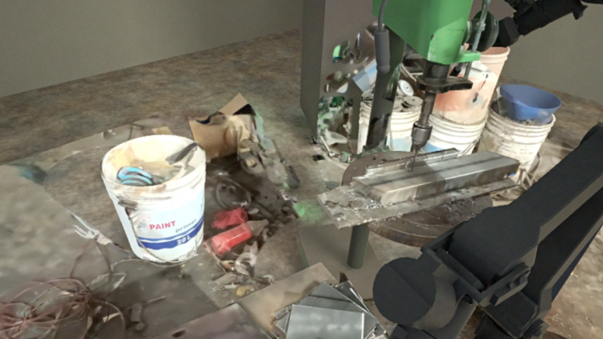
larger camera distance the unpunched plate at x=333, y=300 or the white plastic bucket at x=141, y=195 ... The white plastic bucket.
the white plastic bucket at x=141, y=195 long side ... 479 mm.
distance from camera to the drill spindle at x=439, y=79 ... 823 mm.
